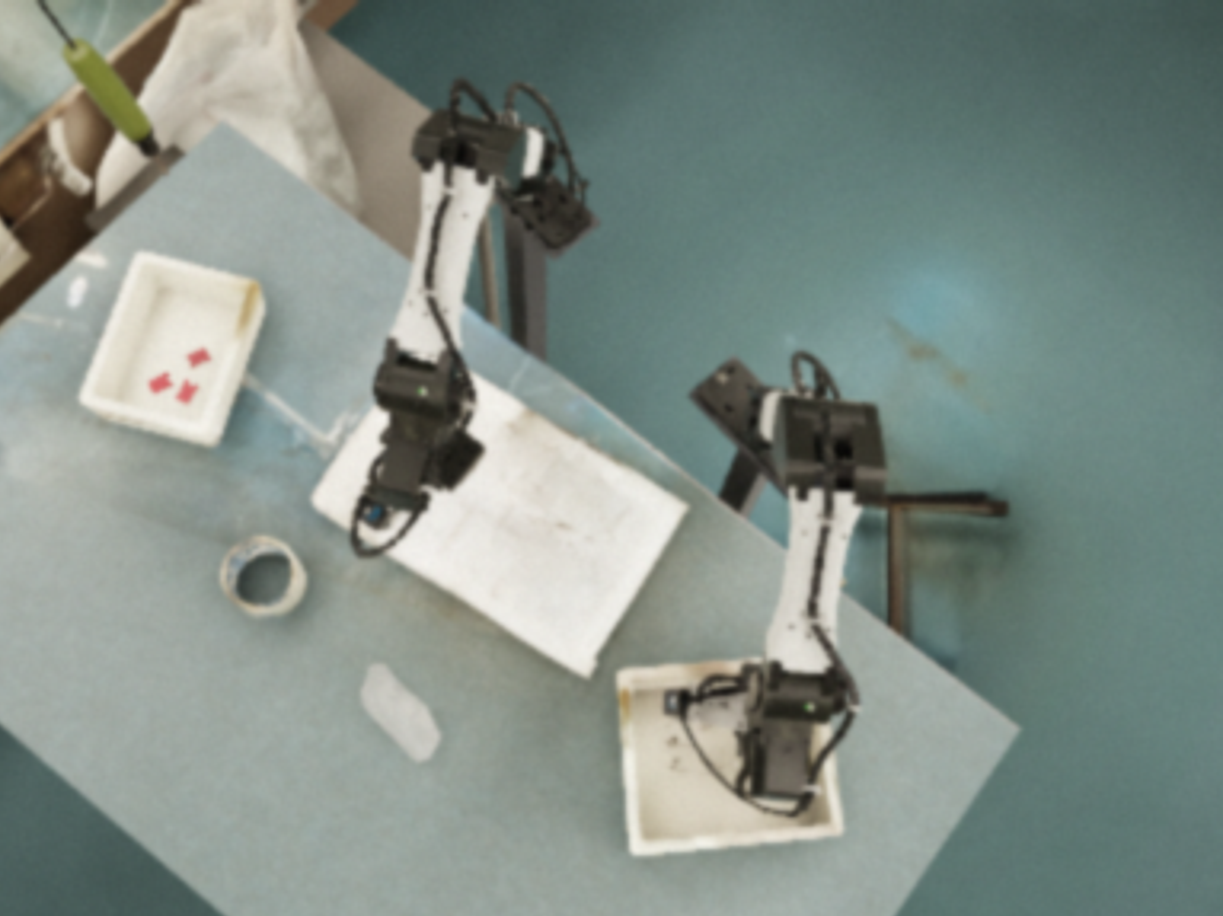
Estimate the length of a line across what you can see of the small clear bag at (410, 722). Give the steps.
Actual span ≈ 10.8 cm
Opposite edges: (367, 680), (434, 746)
Apparent span = √((434 − 367)² + (746 − 680)²) = 94 px
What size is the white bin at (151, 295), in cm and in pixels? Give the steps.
Actual span ≈ 21.0 cm
Opposite edges: (145, 430), (202, 268)
Apparent span = √((202 − 145)² + (430 − 268)²) = 172 px
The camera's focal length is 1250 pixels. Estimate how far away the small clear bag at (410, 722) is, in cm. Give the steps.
Depth = focal length × actual span ÷ apparent span = 1250 × 10.8 ÷ 94 = 143.6 cm
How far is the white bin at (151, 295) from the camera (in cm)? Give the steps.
Depth = focal length × actual span ÷ apparent span = 1250 × 21.0 ÷ 172 = 152.6 cm
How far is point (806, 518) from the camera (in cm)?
112.2
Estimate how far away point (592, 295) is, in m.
2.44
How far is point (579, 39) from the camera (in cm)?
259.7
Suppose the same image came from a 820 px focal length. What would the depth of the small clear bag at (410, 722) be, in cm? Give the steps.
Depth = focal length × actual span ÷ apparent span = 820 × 10.8 ÷ 94 = 94.2 cm
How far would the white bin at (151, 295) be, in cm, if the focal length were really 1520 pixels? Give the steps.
Depth = focal length × actual span ÷ apparent span = 1520 × 21.0 ÷ 172 = 185.6 cm
